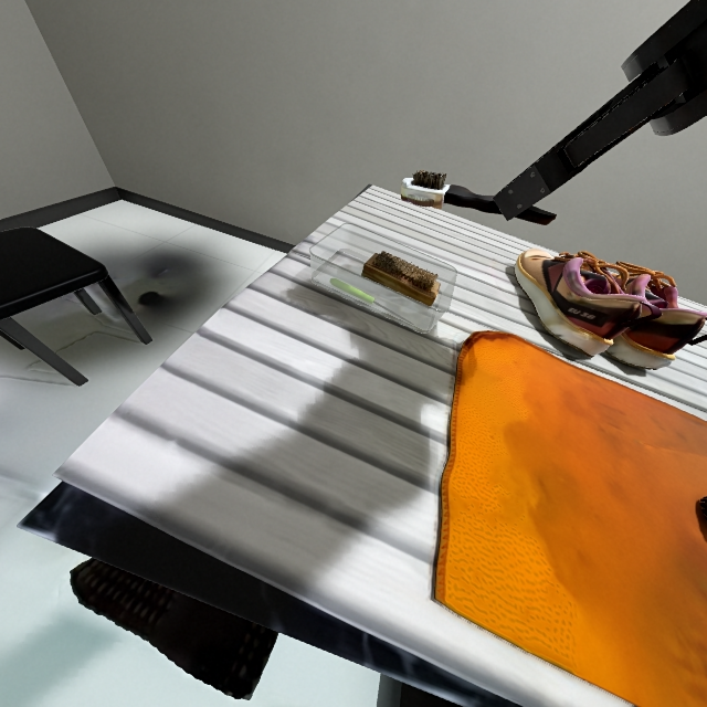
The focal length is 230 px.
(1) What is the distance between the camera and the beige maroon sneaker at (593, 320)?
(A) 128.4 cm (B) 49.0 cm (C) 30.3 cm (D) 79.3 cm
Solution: C
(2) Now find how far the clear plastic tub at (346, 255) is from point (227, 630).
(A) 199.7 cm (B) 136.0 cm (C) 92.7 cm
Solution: C
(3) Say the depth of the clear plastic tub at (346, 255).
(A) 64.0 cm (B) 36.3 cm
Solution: B
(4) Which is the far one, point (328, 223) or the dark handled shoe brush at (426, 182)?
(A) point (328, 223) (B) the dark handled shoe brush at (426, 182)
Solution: A
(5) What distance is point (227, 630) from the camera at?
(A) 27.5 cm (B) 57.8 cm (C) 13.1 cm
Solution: B
